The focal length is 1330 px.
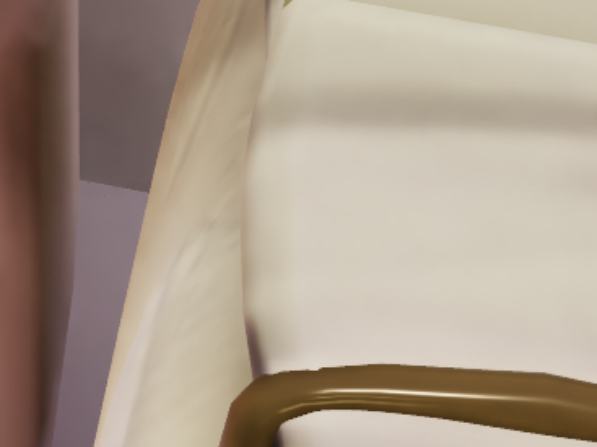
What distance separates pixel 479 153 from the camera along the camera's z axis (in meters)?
0.07

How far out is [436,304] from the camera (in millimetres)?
69

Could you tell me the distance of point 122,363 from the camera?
0.11m

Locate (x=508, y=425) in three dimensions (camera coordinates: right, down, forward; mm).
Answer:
(11, 10, 67)

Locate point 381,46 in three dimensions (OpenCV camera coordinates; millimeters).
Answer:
(5, -10, 74)

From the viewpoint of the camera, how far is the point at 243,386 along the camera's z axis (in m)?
0.09

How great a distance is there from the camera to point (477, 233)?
7.1 centimetres

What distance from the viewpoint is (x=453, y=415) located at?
67 millimetres

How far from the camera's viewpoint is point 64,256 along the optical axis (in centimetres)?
21.5

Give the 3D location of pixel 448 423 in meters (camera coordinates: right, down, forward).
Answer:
(0.008, 0.010, 0.067)

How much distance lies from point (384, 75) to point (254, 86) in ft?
0.19

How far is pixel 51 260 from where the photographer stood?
0.650ft

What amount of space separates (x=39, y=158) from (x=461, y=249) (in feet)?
0.39

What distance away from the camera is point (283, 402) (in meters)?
0.07

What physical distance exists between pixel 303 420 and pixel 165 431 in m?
0.03
